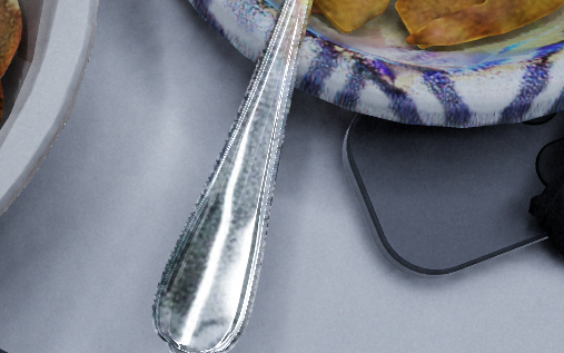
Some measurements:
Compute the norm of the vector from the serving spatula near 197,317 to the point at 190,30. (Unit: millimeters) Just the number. 91
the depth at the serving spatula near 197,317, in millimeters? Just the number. 186
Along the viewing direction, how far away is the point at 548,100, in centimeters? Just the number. 20.8
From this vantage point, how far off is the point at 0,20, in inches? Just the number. 9.2
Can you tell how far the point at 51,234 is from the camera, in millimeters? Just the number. 237
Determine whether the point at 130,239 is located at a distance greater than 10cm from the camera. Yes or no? Yes.
